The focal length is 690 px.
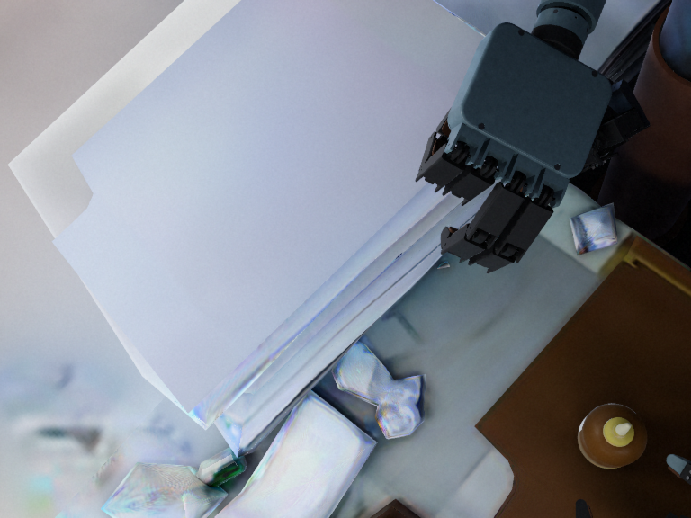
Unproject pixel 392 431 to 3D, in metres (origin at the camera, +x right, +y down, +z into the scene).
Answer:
(0.062, 0.225, 0.903)

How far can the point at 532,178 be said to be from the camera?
0.52 m

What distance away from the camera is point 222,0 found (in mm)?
955

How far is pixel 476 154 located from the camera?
0.51 m

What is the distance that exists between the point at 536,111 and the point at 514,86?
0.03m

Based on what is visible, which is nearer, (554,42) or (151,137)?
(554,42)

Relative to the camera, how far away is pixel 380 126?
2.758 ft

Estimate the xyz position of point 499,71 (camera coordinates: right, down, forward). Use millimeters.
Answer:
(116, -141, 518)

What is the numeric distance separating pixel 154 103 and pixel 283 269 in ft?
1.01

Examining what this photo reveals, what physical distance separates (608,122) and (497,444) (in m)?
0.49

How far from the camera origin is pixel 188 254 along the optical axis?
33.13 inches

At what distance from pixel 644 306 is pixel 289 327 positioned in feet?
1.53

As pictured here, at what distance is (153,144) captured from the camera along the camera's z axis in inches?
35.54

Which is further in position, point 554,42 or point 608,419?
point 608,419

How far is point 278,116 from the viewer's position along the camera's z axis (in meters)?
0.88

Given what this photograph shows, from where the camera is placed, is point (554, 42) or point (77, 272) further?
point (77, 272)

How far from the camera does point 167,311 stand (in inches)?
32.41
